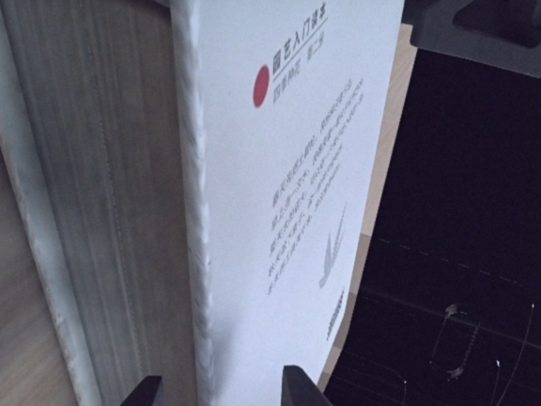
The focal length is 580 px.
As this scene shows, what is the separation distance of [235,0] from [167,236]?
4.3 centimetres

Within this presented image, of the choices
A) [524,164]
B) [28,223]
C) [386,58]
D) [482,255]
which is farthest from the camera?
[482,255]

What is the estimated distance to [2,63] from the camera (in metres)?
0.08

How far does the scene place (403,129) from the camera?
1.60 m

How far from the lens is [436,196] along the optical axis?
1.64 metres

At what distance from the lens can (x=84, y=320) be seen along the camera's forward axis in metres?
0.12

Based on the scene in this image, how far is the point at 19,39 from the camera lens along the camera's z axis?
83mm

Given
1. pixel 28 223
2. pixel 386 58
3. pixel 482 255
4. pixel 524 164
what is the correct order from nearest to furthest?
pixel 28 223
pixel 386 58
pixel 524 164
pixel 482 255

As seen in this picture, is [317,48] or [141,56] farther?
[317,48]

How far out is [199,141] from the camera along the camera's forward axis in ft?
0.23

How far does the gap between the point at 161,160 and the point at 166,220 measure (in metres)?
0.01

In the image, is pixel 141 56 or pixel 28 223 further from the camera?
pixel 28 223

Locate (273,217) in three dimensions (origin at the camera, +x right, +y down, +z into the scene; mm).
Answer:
(1, 3, 110)

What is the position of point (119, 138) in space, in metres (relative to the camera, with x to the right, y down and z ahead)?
(-0.024, -0.010, 0.090)

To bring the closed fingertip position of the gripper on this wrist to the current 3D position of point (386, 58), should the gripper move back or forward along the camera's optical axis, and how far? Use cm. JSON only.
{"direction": "forward", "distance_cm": 8.0}

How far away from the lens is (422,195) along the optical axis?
5.428ft

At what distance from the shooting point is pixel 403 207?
169.3 cm

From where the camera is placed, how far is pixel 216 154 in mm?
75

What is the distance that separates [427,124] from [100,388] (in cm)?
152.8

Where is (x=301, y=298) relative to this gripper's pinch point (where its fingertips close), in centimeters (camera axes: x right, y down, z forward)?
(1.8, -1.0, 5.5)

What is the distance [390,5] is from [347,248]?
9.8 centimetres

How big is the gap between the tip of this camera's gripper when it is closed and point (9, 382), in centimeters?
4.4

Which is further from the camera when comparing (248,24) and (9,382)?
(9,382)

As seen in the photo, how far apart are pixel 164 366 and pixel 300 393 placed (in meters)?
0.05

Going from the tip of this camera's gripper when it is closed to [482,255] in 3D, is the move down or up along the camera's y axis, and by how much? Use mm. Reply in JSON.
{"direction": "down", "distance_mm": 108}

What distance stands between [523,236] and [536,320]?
267 millimetres

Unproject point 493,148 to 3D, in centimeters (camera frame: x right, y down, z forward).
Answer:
(57.1, -13.8, 153.4)
